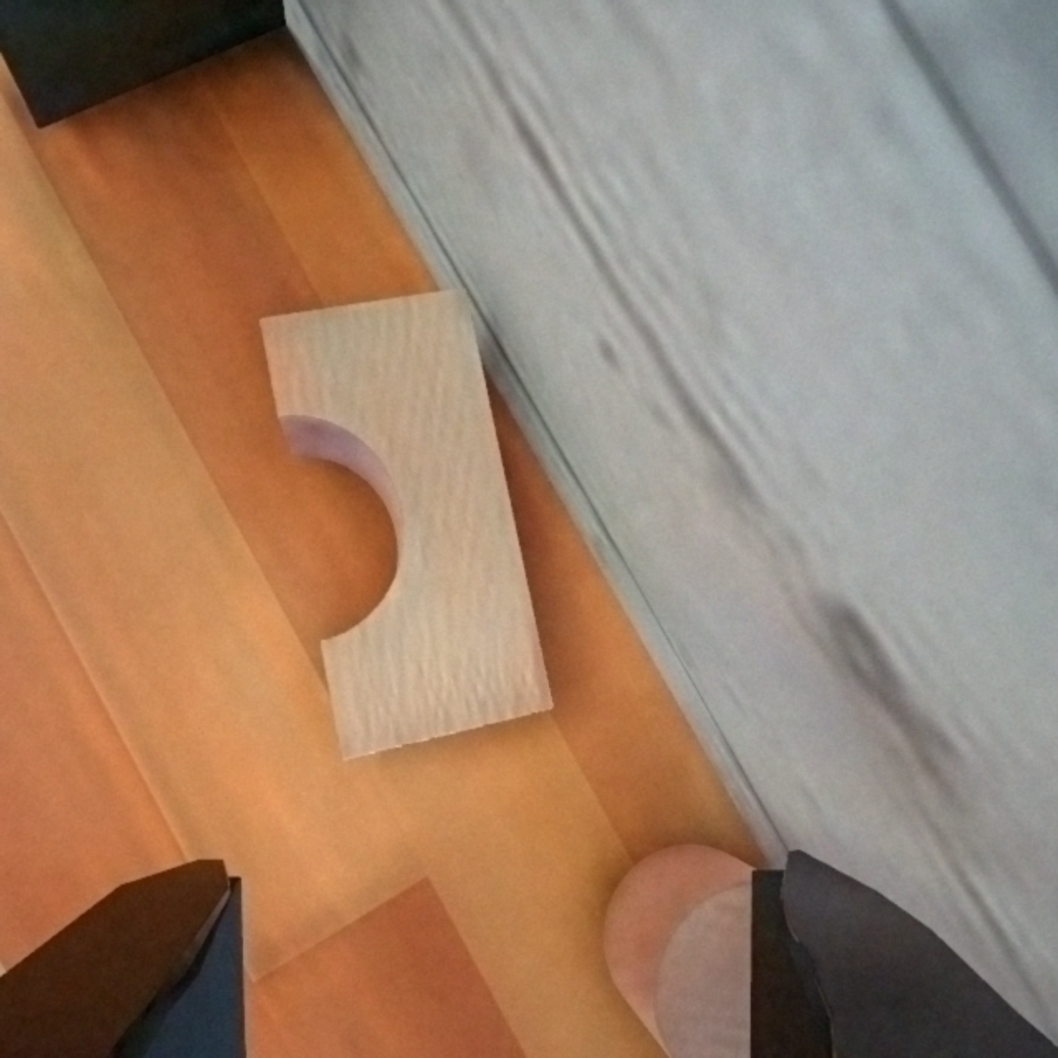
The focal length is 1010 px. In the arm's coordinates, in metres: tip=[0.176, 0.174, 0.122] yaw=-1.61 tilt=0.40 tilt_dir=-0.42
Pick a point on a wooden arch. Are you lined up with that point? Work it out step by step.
Wooden arch: pixel (452, 667)
Spot straight below the gripper: (454, 842)
Error right in the picture ≈ -0.003 m
Error up in the picture ≈ 0.028 m
Picture right, in the arm's axes = (cos(yaw), sin(yaw)) = (cos(-1.61), sin(-1.61)) = (-0.039, -0.999)
Picture up, in the arm's axes = (-sin(yaw), cos(yaw)) = (0.999, -0.039)
Move = error right × picture right + error up × picture up = -0.003 × (-0.039, -0.999) + 0.028 × (0.999, -0.039) = (0.028, 0.002) m
New position = tip + move = (0.176, 0.174) + (0.028, 0.002) = (0.204, 0.176) m
Length of the move = √(0.028² + 0.002²) = 0.028 m
Lined up (within 0.02 m)? 0.028 ≥ 0.02, so no
